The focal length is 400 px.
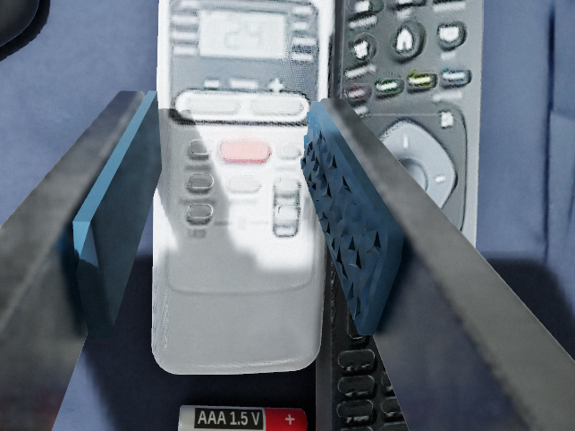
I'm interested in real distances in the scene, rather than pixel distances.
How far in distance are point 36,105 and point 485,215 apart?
0.523ft

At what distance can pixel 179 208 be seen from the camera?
0.366 feet

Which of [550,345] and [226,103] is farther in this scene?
[226,103]

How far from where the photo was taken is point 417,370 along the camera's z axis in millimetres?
48

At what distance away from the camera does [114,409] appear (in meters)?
0.134

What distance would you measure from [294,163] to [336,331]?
0.051m

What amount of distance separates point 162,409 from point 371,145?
0.118 metres

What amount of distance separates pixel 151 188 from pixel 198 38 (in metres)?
0.049

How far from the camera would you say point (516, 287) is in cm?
16.5

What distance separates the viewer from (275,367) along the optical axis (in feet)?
0.409

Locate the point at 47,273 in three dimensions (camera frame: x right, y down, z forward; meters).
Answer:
(-0.025, 0.006, 0.040)

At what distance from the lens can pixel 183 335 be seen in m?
0.116

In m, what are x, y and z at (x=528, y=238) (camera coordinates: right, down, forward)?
(0.088, 0.008, 0.163)

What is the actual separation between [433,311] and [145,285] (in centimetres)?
10.8

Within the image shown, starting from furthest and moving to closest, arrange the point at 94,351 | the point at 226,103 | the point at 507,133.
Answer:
the point at 507,133, the point at 94,351, the point at 226,103

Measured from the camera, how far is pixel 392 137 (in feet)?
0.389

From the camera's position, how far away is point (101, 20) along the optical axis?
0.118m

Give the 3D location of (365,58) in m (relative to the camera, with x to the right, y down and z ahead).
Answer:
(0.021, -0.044, 0.115)

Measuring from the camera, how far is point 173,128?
10.8 cm

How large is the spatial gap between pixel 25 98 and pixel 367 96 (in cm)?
10.4

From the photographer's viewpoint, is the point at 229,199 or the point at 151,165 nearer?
the point at 151,165

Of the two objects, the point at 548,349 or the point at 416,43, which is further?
the point at 416,43

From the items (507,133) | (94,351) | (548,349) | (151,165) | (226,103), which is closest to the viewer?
(548,349)
